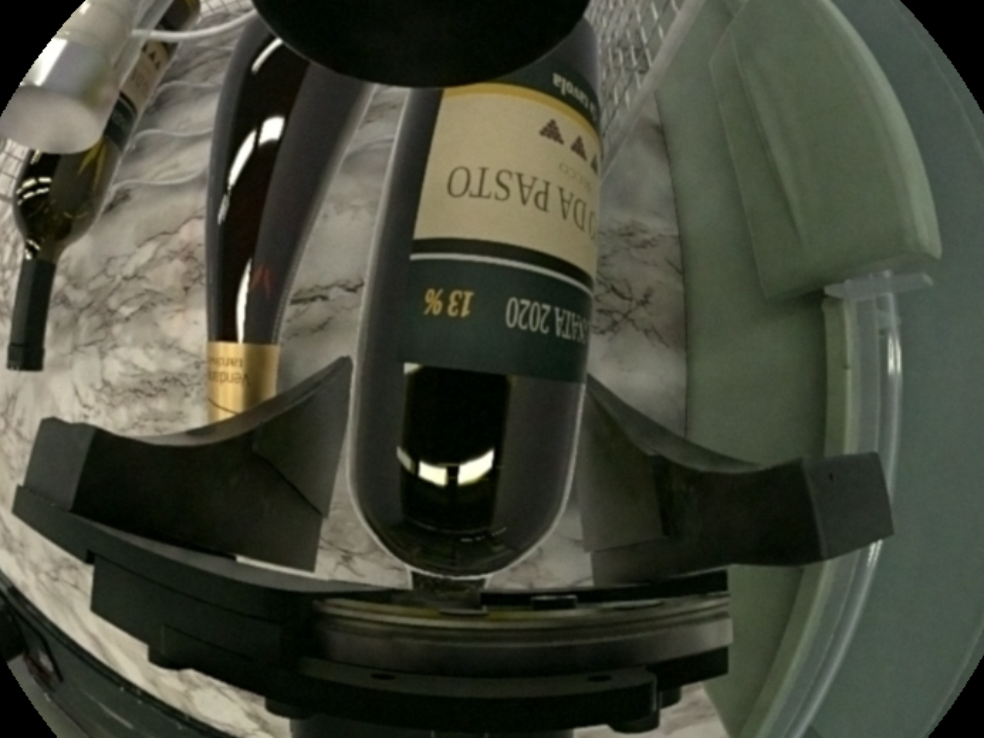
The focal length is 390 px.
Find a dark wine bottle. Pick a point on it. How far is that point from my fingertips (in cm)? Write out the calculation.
Where the fingertips would meet: pixel (459, 353), depth ≈ 14.1 cm
Dark wine bottle: pixel (497, 224), depth ≈ 8.9 cm
Forward = object depth − fingertip depth = 8.9 − 14.1 = -5.2 cm
Right of the fingertips ≈ 1.4 cm
Down from the fingertips ≈ -2.7 cm
Total distance = √(forward² + right² + down²) = √((-5.2)² + 1.4² + (-2.7)²) = 6.0 cm
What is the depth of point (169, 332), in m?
0.158
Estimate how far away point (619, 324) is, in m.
0.170
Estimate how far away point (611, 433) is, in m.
0.101
